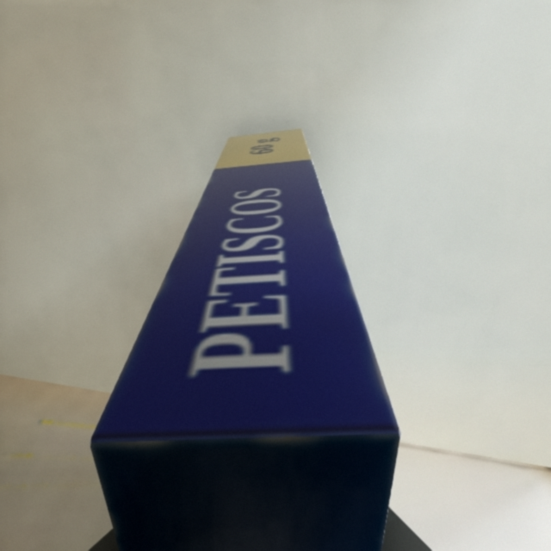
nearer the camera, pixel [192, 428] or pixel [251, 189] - Pixel [192, 428].
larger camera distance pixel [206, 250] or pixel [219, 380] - Pixel [206, 250].
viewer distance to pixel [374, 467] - 0.04 m.
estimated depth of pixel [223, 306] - 0.05 m.
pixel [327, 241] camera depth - 0.06 m.
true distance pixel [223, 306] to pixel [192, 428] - 0.02 m.
